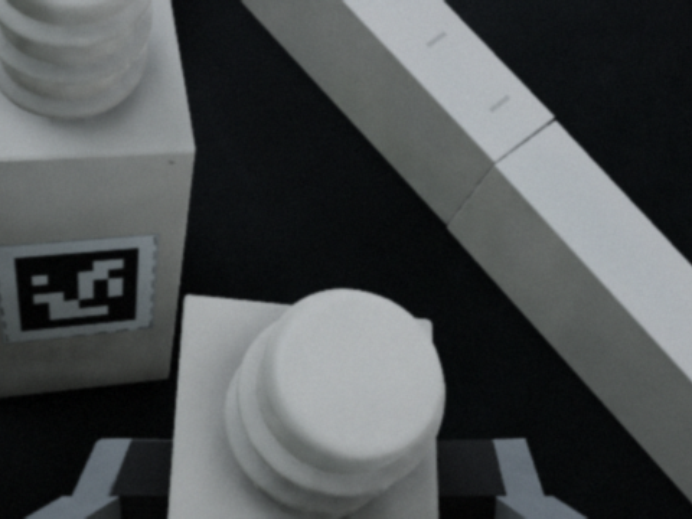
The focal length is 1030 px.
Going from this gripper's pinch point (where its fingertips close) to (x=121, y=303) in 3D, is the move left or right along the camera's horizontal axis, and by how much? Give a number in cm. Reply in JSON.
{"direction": "left", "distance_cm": 3.4}

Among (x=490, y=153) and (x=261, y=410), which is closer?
(x=261, y=410)

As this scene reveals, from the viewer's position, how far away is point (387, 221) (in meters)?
0.231

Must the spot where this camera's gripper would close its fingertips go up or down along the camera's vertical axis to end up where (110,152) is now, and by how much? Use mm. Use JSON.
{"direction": "up", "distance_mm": 48}

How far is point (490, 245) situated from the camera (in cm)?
22.4

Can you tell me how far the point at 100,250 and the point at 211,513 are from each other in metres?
0.059

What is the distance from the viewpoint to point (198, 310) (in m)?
0.135

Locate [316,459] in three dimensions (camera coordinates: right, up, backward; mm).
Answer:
(-3, -21, -109)

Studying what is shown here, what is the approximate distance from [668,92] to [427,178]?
0.268 ft

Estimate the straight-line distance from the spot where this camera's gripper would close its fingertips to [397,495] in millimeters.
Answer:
27

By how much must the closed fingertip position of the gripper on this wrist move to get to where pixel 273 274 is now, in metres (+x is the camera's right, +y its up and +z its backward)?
(-0.010, 0.029, -0.062)

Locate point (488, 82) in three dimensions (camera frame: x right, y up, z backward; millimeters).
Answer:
(30, 37, -217)

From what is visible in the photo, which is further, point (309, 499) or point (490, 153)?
point (490, 153)

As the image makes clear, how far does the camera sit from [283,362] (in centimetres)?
10.9

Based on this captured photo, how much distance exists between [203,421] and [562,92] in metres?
0.162

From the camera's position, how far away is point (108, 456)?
14.4cm

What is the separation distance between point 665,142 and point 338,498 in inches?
6.86

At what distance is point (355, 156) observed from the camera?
0.774 ft

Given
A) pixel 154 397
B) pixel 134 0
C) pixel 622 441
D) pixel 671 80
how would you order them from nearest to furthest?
pixel 134 0
pixel 154 397
pixel 622 441
pixel 671 80

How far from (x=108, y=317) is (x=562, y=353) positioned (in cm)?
10.0

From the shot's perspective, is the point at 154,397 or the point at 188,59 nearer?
the point at 154,397

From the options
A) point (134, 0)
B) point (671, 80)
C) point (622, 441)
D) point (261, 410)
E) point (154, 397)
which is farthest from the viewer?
point (671, 80)

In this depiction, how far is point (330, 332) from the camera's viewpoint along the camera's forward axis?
0.366 feet

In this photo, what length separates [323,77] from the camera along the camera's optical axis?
23.7cm

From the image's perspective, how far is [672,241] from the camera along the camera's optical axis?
0.818ft

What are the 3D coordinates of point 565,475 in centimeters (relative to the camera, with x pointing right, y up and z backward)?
(4.6, -4.5, -21.6)
